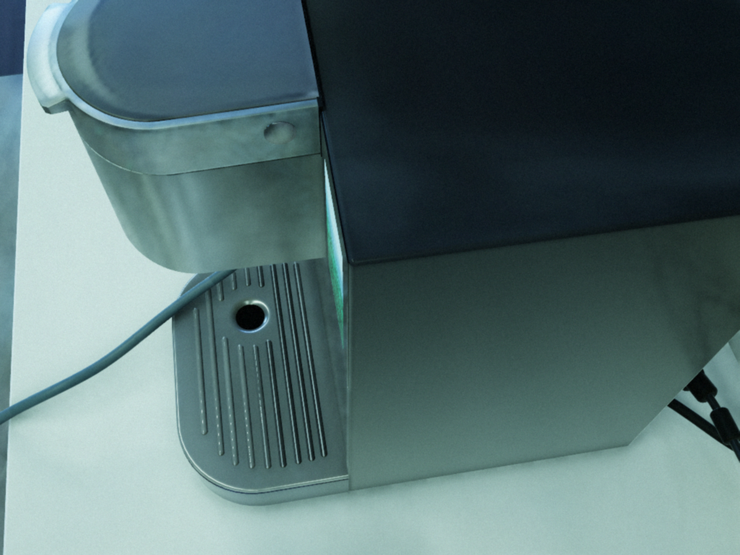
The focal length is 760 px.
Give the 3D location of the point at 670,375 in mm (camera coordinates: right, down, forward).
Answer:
(186, 61, 472)

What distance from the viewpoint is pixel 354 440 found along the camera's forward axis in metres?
0.476

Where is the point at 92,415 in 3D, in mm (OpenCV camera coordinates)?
(-220, 109, 604)

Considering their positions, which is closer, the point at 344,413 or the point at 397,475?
the point at 344,413

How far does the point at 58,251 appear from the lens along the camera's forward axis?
68.1cm

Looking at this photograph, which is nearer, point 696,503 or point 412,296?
point 412,296

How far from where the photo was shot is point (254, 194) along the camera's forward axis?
382 millimetres

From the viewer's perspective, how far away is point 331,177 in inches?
12.70

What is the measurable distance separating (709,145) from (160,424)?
1.469 feet

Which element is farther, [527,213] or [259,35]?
[259,35]

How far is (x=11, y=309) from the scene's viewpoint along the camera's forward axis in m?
1.616

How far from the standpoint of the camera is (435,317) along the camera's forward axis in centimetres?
34.8

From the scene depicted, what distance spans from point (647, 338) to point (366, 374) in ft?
0.510

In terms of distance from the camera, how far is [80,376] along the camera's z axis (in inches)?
22.98

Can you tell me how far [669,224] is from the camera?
12.28 inches

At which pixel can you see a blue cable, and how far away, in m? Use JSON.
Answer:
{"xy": [207, 282], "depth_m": 0.599}

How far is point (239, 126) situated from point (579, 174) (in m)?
0.149

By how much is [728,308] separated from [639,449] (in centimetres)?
23.5
